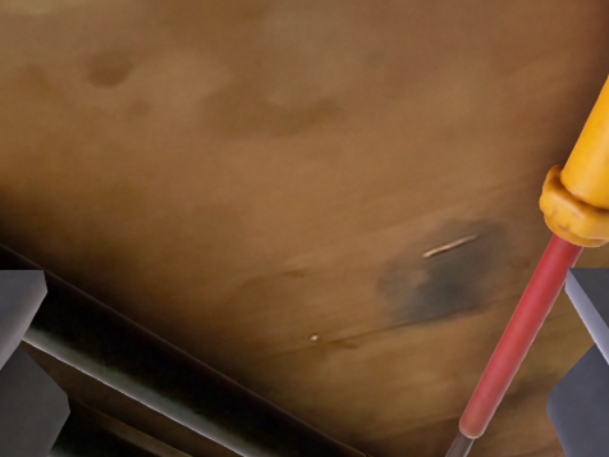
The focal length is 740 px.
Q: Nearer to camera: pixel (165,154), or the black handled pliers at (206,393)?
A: Pixel (165,154)
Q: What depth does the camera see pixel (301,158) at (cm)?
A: Approx. 18.5cm
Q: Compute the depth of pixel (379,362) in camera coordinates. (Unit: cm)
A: Approx. 23.1cm
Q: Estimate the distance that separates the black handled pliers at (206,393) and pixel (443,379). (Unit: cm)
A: Approx. 8.0cm
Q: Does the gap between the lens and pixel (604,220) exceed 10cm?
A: Yes
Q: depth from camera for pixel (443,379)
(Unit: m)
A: Approx. 0.239m
